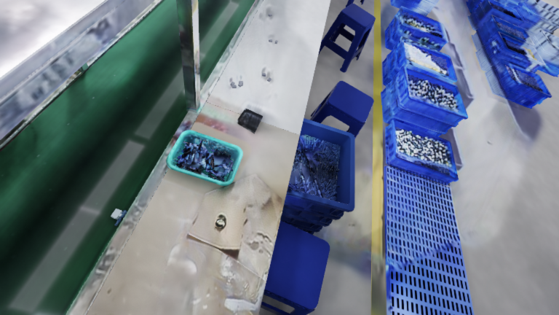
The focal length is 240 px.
(1) From the camera's point of view, is the spot at pixel x=81, y=165 or the spot at pixel x=370, y=285 farther away?
Solution: The spot at pixel x=370, y=285
(2) Need to know if the spot at pixel x=36, y=196 is further from the camera than the spot at pixel x=266, y=50. Return a boolean.
Solution: False
(3) The spot at pixel x=145, y=249 is how far from the camera?
Solution: 0.67 m
(4) The spot at pixel x=177, y=181 is less than 0.4 m from camera, true? Return a boolean.
Solution: False
(5) Please tell me the depth of the spot at pixel x=4, y=277 as seen from the camera.
Solution: 0.57 m
(6) How far is the spot at pixel x=370, y=285 located from the spot at pixel x=4, y=277?
Solution: 1.62 m
